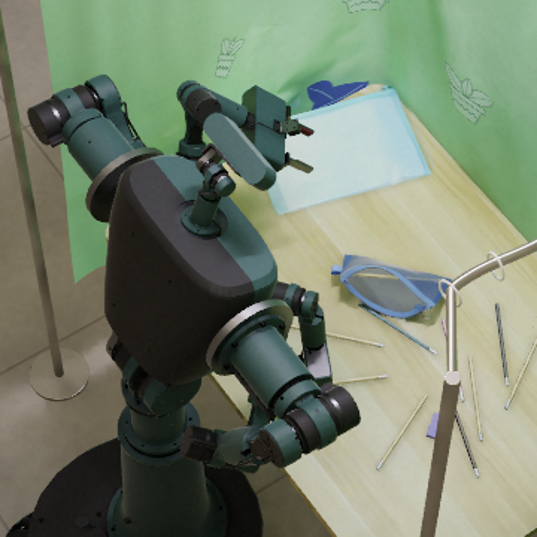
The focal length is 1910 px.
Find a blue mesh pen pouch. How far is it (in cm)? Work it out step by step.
Pixel: (388, 291)
Edges: (340, 277), (438, 302)
Size in pixels = √((438 − 340)² + (302 − 277)²) = 101 px
True size ≈ 19.8 cm
Depth = focal length × true size ÷ size in pixels = 1910 × 19.8 ÷ 101 = 374.4 cm
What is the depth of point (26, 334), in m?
4.55
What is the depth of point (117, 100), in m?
3.45
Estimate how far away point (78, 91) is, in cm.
342.4
